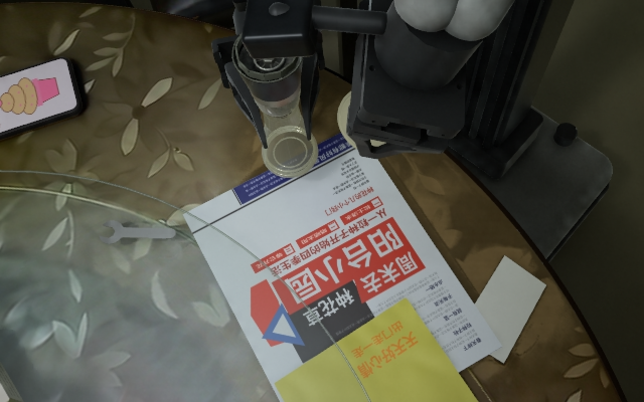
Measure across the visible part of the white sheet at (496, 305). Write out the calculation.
Actual size: about 5.0 cm
Edges: (480, 296), (526, 321)
Size in the image = sqrt((526 - 480)^2 + (321 - 296)^2) = 52 px
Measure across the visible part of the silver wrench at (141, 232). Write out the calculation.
Actual size: about 6.4 cm
Edges: (114, 232), (176, 232)
Size in the image = 176 - 114 = 62 px
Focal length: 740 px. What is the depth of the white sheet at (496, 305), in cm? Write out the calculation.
Depth = focal length * actual size / size in the image = 740 * 5.0 / 52 = 71.2 cm
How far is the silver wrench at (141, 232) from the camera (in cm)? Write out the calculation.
Depth = focal length * actual size / size in the image = 740 * 6.4 / 62 = 76.4 cm
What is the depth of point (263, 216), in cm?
78.4
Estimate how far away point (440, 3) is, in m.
0.396
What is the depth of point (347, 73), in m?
1.665
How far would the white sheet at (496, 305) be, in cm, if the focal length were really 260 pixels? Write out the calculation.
Depth = focal length * actual size / size in the image = 260 * 5.0 / 52 = 25.0 cm
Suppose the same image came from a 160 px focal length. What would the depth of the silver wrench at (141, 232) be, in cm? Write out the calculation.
Depth = focal length * actual size / size in the image = 160 * 6.4 / 62 = 16.5 cm
